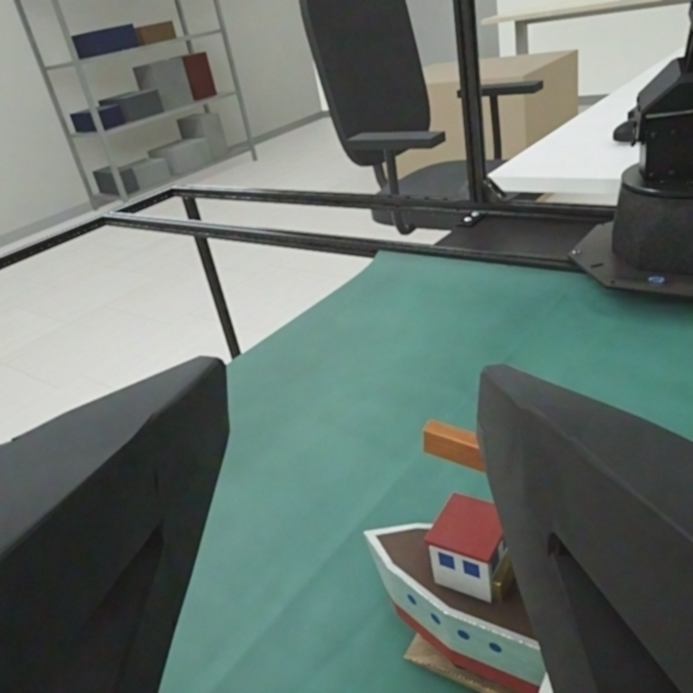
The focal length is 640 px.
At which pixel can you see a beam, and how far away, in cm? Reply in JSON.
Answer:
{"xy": [437, 439], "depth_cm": 27.6}

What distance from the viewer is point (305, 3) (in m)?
1.674

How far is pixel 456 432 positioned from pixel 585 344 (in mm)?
325

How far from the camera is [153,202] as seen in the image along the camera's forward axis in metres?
1.264

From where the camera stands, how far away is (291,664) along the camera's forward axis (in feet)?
1.107

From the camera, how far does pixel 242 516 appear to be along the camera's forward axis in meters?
0.443

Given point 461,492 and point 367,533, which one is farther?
point 461,492

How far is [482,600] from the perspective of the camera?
290 mm

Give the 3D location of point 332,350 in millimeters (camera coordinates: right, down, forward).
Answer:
(-14, 4, 625)

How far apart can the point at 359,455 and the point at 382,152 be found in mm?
1592

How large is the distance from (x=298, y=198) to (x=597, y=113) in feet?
2.347

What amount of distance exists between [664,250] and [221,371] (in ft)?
1.925

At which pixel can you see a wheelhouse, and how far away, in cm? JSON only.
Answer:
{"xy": [472, 535], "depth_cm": 28.5}

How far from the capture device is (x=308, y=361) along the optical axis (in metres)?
0.615

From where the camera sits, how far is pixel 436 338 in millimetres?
608

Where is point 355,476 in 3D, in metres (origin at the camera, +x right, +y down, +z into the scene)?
(0.006, 0.093, 0.458)

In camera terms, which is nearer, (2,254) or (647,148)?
(647,148)

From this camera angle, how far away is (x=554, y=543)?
0.210 ft

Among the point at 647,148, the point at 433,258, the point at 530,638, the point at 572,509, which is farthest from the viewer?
the point at 433,258
